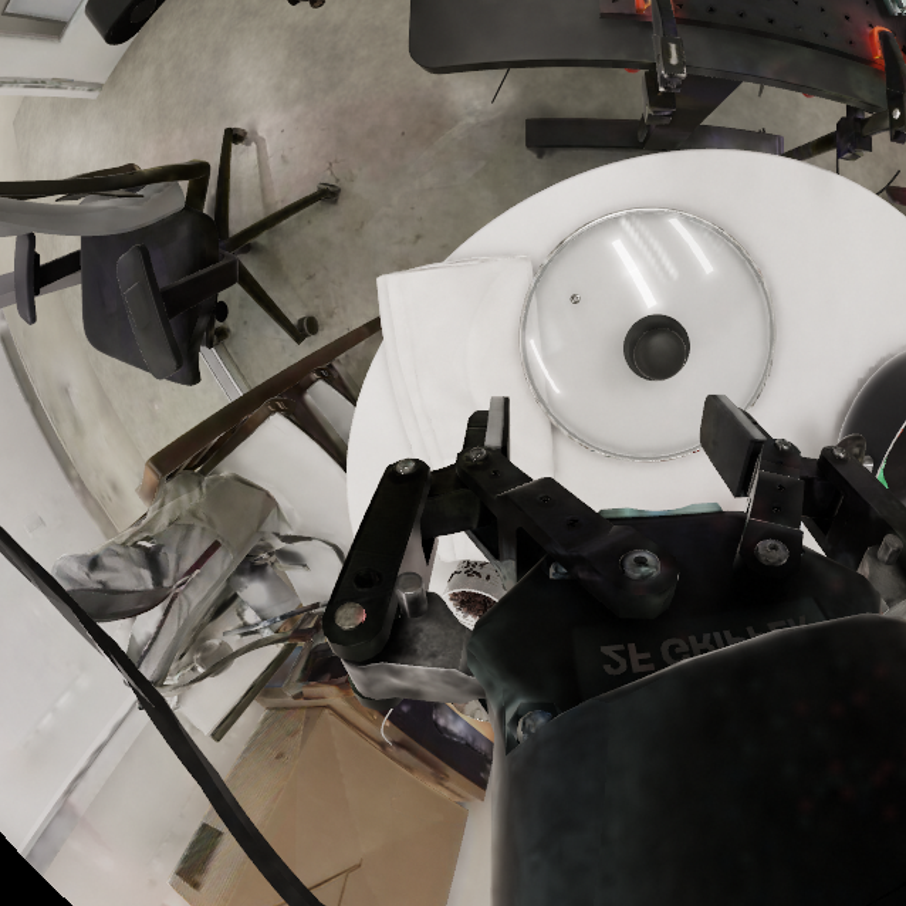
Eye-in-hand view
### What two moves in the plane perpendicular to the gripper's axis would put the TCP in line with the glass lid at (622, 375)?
Right by 6.3 centimetres, down by 7.7 centimetres.

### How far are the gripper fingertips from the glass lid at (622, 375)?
24.1 centimetres.

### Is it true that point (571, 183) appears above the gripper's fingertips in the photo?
Yes.

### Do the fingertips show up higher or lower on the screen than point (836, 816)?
Higher.

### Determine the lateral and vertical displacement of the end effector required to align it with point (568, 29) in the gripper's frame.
Right by 0.9 centimetres, up by 22.0 centimetres.

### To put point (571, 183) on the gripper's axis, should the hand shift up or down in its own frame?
Up.

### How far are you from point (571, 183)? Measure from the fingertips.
28.4 centimetres.

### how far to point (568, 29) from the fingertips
31.4 centimetres.

